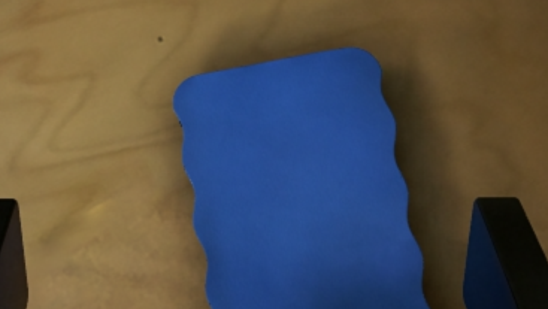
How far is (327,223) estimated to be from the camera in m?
0.26

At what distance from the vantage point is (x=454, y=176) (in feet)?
0.93

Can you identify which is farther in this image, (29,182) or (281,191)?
(29,182)

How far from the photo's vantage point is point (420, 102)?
286 millimetres

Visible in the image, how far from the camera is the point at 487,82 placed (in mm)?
286

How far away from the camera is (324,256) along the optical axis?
0.848 feet

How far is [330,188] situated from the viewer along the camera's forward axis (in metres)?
0.26

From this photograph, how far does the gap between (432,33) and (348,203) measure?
2.27 inches

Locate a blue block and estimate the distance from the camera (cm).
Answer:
(354, 308), 25.7 cm

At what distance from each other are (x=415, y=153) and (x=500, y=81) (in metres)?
0.03

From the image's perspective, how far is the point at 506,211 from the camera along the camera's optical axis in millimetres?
175

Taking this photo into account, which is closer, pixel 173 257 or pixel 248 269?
pixel 248 269

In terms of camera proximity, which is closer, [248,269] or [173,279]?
[248,269]

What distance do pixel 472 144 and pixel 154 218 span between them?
8.6 cm

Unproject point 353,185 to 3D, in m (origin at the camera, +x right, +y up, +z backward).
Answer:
(0.019, -0.008, -0.260)

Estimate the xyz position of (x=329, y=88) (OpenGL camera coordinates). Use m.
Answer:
(0.013, 0.016, -0.263)

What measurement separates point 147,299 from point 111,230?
20mm

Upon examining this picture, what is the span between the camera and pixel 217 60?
0.29 m
